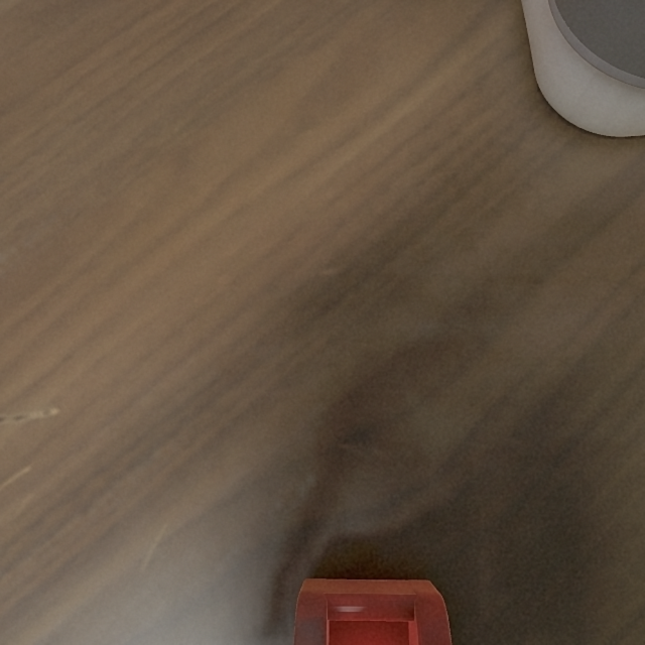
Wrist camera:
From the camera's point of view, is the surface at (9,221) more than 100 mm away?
Yes
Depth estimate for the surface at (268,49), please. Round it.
I'd estimate 21 cm.
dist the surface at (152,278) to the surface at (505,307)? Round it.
Close to 11 cm.
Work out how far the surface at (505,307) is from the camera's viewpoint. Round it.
About 19 cm.
